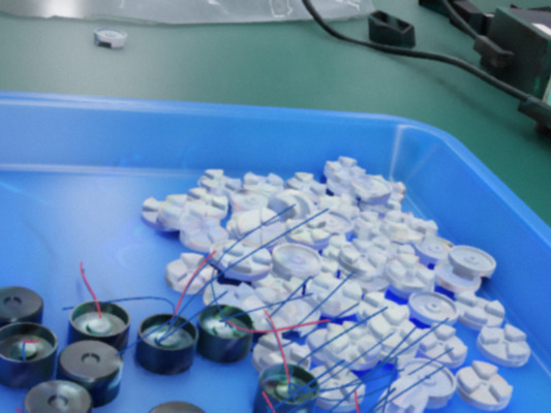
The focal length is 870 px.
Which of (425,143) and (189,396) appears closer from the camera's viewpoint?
(189,396)

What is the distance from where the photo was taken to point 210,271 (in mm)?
330

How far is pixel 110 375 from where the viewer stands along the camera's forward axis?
262 mm

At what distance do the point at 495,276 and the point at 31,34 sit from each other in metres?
0.329

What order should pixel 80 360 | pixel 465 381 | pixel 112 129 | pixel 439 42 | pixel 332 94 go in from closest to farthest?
pixel 80 360
pixel 465 381
pixel 112 129
pixel 332 94
pixel 439 42

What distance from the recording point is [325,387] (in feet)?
0.929

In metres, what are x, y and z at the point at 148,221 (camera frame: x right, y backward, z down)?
(-0.052, -0.361, 0.006)

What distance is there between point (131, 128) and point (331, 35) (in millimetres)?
292

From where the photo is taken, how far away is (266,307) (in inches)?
11.57

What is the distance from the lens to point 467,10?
729 millimetres

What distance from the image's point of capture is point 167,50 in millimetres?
562

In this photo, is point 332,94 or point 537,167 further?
point 332,94

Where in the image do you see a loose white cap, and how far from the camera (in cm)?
[491,393], 29.9 cm

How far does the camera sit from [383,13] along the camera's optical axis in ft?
2.212

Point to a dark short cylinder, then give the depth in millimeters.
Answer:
(84, 359), 267 millimeters

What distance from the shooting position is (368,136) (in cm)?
44.0

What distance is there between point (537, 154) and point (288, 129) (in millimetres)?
177

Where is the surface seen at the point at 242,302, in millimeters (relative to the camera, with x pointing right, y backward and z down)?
(-12, -321, 35)
